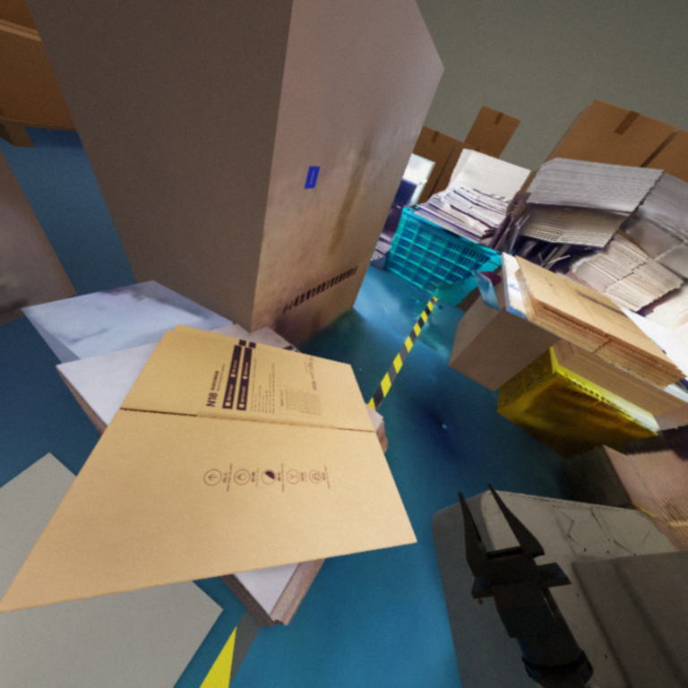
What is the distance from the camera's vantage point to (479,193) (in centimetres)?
132.2

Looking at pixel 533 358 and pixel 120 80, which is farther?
pixel 533 358

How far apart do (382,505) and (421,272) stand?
151.2cm

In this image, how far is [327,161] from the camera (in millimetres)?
487

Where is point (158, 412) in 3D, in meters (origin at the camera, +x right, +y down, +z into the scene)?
(-0.277, 0.102, 0.362)

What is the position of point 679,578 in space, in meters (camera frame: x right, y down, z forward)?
(0.463, 0.323, 0.335)

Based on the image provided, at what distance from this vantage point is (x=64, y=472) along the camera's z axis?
1.702 feet

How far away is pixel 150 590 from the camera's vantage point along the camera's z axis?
44.4cm

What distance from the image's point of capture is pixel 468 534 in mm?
314

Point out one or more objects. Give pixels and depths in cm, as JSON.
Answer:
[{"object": "flat brown carton", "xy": [262, 468], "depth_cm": 36.1}, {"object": "teal plastic crate", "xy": [425, 243], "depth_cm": 154.7}]

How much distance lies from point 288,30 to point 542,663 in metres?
0.728

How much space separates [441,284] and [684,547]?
137.3 centimetres

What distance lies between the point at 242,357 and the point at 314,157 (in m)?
0.417

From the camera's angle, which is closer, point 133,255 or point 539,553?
point 539,553

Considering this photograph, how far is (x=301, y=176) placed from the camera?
17.49 inches

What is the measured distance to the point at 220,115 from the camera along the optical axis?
14.78 inches

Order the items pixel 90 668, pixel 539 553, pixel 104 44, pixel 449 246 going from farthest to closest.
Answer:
pixel 449 246 > pixel 104 44 > pixel 90 668 > pixel 539 553

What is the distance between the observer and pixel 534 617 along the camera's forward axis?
0.212m
